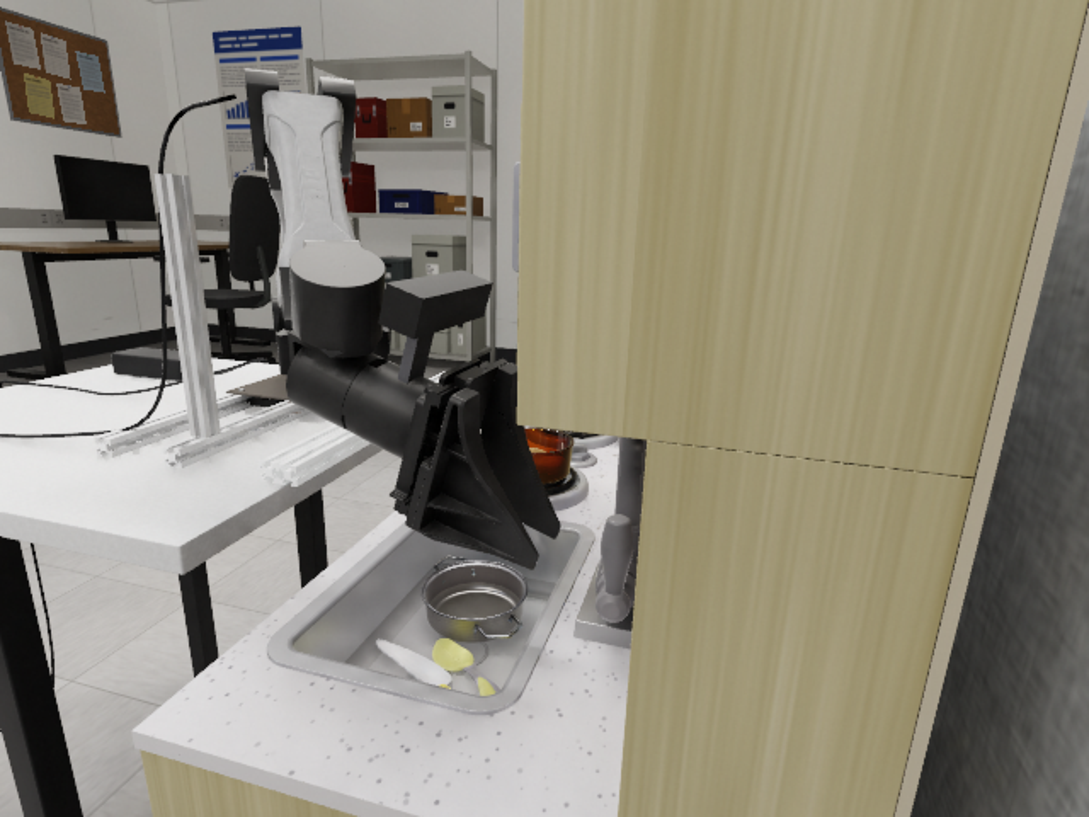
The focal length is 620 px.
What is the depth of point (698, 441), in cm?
22.0
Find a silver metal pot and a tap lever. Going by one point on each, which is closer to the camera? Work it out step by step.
Silver metal pot: at (473, 589), depth ≈ 61.7 cm
Tap lever: at (611, 547), depth ≈ 40.2 cm
Depths: 40.2 < 61.7
Closer: tap lever
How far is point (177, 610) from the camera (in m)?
1.459
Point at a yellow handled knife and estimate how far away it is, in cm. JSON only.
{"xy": [419, 662], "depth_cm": 50.4}
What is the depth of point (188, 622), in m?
1.183
